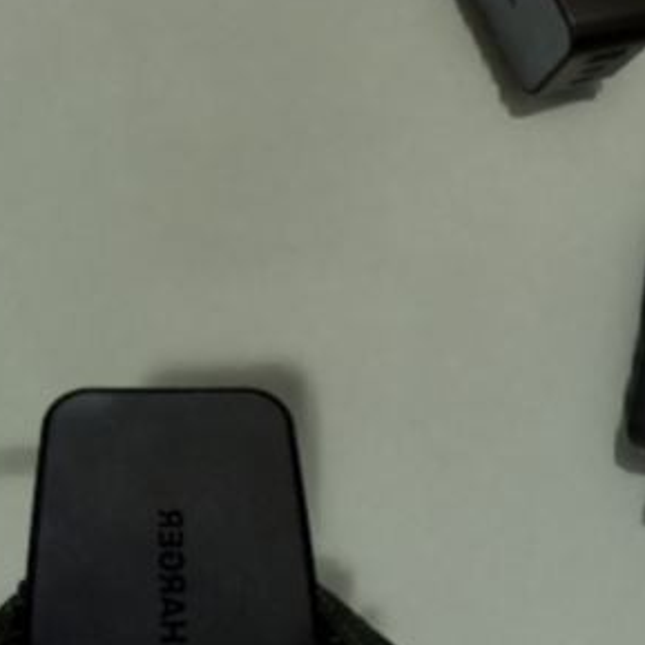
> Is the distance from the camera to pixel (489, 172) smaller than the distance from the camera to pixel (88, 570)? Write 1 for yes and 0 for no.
0
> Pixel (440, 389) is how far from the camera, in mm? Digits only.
162
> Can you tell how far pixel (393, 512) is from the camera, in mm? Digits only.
161
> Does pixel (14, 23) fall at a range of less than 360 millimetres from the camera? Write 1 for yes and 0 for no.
1
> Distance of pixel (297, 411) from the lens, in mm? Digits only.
160
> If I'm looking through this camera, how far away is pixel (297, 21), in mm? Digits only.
162
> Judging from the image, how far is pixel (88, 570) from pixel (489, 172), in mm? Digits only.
141
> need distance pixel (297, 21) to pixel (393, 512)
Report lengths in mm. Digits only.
141
